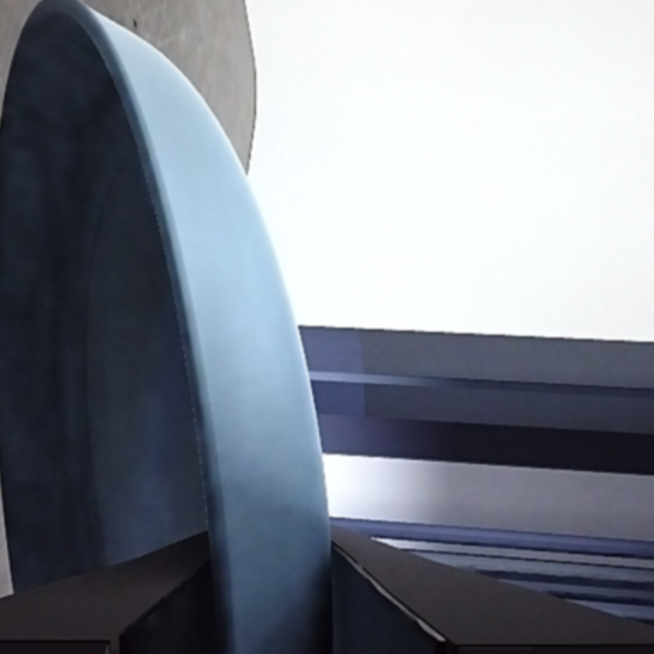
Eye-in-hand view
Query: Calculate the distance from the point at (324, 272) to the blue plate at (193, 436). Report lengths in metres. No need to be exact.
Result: 1.15
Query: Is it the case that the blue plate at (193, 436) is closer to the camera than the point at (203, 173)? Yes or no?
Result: No.
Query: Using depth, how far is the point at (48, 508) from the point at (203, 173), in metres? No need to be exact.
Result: 0.18
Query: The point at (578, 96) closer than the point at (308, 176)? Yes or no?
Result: Yes.
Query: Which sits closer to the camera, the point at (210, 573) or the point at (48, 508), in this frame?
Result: point at (210, 573)
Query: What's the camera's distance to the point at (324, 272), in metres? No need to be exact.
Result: 1.31
